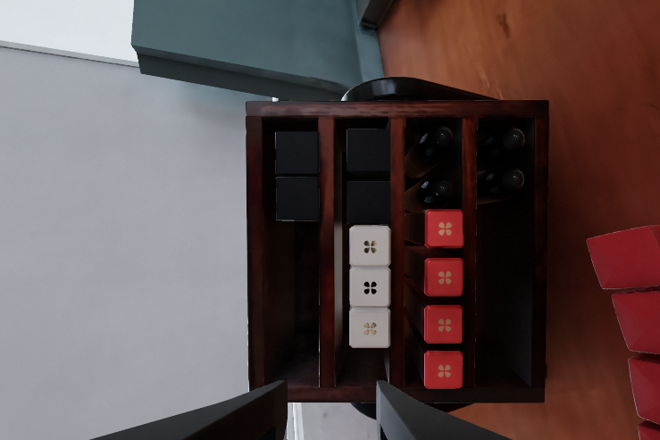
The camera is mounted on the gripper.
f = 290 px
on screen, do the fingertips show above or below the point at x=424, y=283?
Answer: In the photo, the fingertips are below the point at x=424, y=283.
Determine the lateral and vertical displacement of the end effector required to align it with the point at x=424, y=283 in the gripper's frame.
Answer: It's 4.4cm right and 2.9cm up in the gripper's frame.
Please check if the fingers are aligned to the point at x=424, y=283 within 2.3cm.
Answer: no
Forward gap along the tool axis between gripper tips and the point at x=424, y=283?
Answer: Something like 5.2cm.
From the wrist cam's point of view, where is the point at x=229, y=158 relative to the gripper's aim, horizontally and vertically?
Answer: 15.6cm left and 14.3cm up, then it's aligned.
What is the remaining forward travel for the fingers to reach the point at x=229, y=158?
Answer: Looks like 27.6cm.
